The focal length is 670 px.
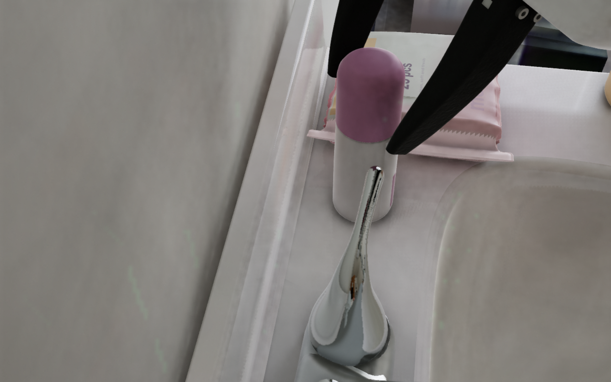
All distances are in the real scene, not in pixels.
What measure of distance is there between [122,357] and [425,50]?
1.066 feet

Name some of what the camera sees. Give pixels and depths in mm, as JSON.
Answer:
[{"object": "faucet handle", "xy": [354, 335], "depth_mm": 330}]

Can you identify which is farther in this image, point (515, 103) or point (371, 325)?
point (515, 103)

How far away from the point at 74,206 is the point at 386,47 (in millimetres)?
337

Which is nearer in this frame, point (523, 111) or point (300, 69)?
point (300, 69)

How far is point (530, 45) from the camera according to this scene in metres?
1.63

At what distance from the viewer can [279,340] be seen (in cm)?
37.5

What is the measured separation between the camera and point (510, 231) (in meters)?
0.47

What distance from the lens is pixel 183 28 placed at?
0.843 feet

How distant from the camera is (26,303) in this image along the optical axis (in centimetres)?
16.0

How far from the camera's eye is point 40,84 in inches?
6.16

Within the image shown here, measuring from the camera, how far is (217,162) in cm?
33.2

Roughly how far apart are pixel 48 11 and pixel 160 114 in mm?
86

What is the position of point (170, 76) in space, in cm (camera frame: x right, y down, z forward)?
(-5.0, -4.2, 24.8)

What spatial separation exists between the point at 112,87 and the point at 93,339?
7.6 centimetres

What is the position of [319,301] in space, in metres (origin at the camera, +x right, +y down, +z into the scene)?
(0.007, 0.056, 0.341)

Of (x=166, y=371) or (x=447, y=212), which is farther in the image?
(x=447, y=212)

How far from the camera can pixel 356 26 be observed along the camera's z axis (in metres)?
0.37
